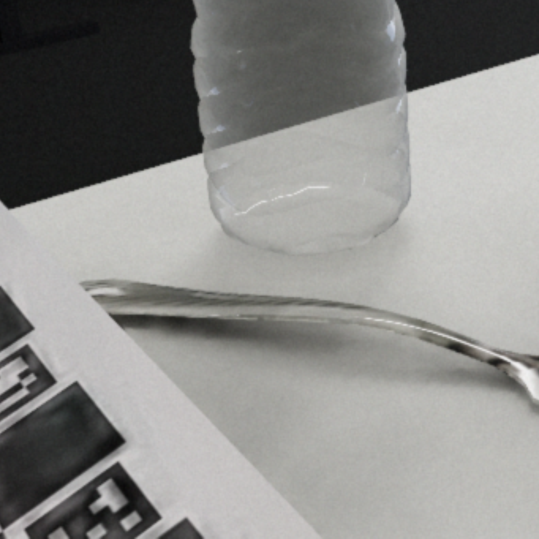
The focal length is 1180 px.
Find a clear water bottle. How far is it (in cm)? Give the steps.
Position in the image: (299, 24)
Edge pixels: (194, 83), (406, 72)
Size in pixels = sqrt((406 - 194)^2 + (83 - 72)^2) = 212 px
True size: about 6.3 cm
Depth = focal length * true size / size in pixels = 1180 * 6.3 / 212 = 35.1 cm
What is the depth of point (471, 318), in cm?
32.5
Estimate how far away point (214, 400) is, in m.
0.297
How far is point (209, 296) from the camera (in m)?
0.335
